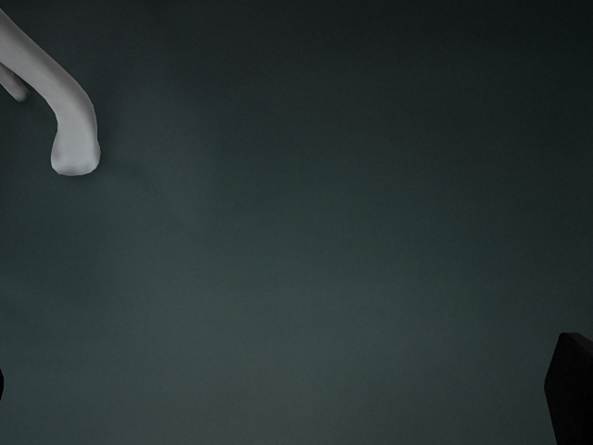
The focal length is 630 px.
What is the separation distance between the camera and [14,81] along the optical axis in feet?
3.342

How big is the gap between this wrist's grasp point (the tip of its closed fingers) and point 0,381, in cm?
5.0

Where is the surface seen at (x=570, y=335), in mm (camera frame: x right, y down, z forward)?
(46, 19, 107)

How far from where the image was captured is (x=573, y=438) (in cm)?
10.5

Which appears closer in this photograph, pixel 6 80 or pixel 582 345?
pixel 582 345

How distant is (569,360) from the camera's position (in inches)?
4.19

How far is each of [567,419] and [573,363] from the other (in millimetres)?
10

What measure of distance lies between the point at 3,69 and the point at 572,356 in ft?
3.450

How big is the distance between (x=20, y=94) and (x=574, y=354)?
1.088m

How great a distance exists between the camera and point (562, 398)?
109 mm

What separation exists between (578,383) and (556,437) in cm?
1.4

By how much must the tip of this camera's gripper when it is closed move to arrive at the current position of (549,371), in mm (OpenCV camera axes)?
(49, 3, 1)

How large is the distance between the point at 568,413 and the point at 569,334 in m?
0.013

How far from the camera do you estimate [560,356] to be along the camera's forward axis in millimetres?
110

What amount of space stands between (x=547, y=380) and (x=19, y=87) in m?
1.074

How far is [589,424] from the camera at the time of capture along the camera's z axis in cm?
10.1

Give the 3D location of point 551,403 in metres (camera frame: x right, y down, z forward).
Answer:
(0.046, 0.032, 0.113)

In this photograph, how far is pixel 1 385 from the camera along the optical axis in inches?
4.51

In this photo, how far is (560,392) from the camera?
0.361 feet

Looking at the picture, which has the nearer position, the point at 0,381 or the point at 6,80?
the point at 0,381

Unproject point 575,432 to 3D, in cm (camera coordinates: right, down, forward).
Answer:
(4.6, 3.4, 10.4)

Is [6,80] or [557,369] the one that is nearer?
[557,369]

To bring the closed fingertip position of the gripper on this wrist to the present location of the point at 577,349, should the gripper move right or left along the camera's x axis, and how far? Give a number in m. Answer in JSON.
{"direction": "right", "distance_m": 0.050}

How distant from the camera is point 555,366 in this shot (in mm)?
112
